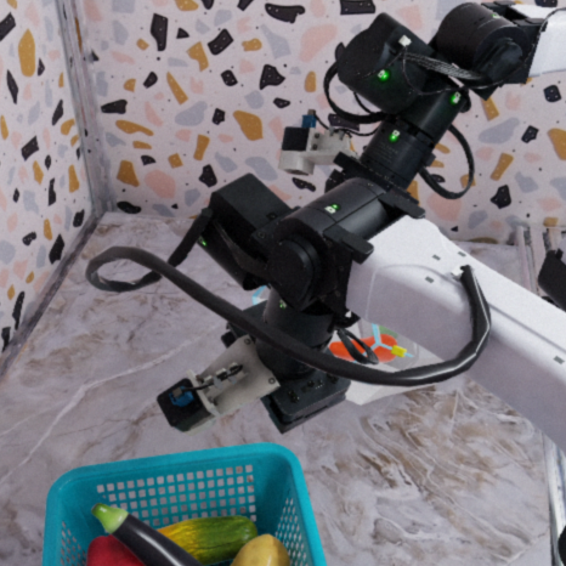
Q1. Quick sanity check: the teal plastic basket located at (278,469) more than 2100 millimeters out from the camera?
A1. no

Q2. Could you estimate how far pixel (38,26) is from the camera? [millimeters]
A2. 1160 millimeters

Q3. which of pixel (293,369) and pixel (510,450) does the camera see from farther away
A3. pixel (510,450)

Q4. Is pixel (549,265) nearer to the camera than pixel (355,191), or the other way round?
A4. pixel (355,191)

Q5. How much distance separates the camera from pixel (27,311)? [millimeters]
A5. 1218 millimeters

Q6. From this vantage point, how far off is pixel (11,320)? [millimeters]
A6. 1169 millimeters

